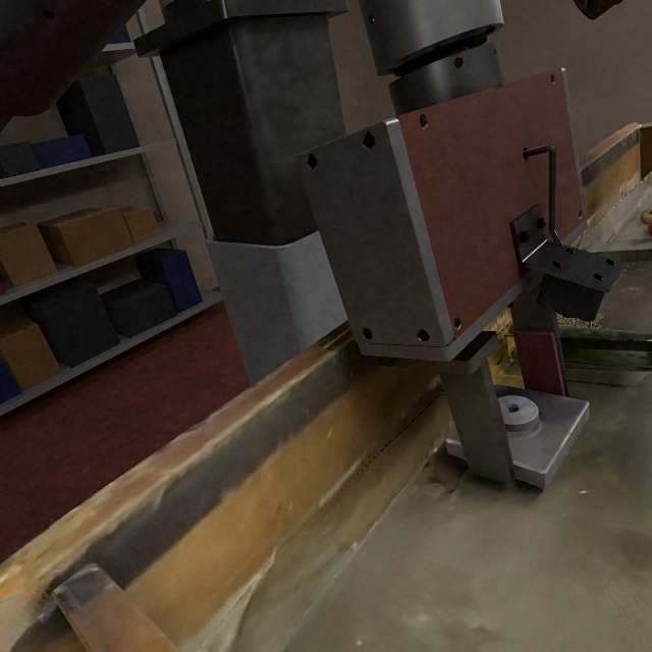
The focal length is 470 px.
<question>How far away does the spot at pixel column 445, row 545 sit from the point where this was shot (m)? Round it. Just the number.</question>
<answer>0.21</answer>
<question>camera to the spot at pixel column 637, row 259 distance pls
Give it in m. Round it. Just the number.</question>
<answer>0.44</answer>
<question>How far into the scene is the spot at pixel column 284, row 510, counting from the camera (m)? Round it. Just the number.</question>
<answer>0.20</answer>
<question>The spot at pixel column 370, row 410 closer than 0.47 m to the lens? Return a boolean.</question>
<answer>True</answer>
